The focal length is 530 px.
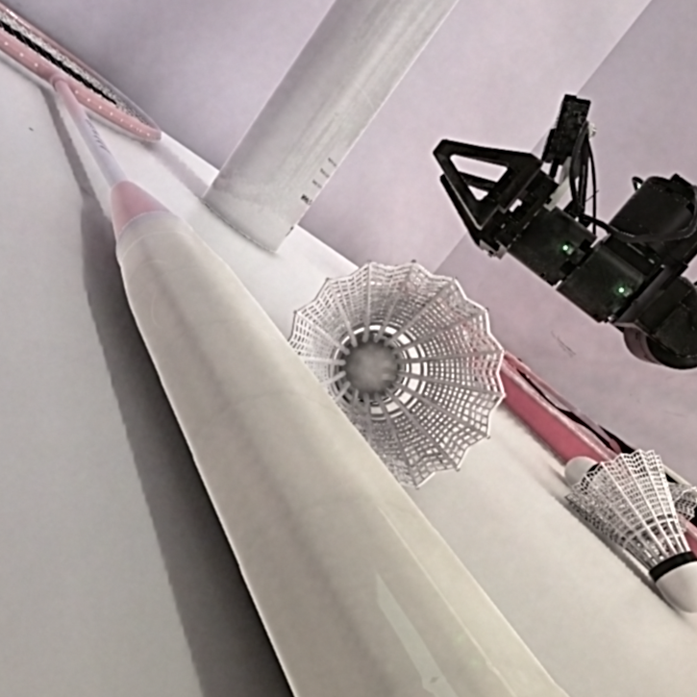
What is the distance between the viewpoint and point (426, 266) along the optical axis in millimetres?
1048

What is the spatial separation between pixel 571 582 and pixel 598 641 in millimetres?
34

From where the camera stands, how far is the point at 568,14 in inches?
34.25

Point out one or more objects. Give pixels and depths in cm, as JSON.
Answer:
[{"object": "white shuttlecock tube", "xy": [385, 41], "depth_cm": 33.4}, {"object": "badminton racket", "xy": [306, 502], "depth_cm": 6.9}]

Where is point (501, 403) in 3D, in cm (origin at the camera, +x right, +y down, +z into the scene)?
(16.4, 5.9, 56.4)

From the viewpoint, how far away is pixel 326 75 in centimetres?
33.7

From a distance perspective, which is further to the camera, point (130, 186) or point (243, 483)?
point (130, 186)

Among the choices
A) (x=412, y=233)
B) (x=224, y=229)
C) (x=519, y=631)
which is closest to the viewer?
(x=519, y=631)

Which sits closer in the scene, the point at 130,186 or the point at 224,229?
the point at 130,186

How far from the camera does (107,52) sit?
554mm

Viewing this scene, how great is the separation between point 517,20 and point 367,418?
0.873 metres

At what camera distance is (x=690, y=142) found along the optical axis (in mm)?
850

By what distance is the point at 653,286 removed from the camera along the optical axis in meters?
0.458

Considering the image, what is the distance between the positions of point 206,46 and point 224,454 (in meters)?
0.648

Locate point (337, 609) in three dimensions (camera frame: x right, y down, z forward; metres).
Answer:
(-0.001, 0.029, 0.059)

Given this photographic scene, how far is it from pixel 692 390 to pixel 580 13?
641 millimetres

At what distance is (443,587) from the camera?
0.202 ft

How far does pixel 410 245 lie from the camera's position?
0.986 meters
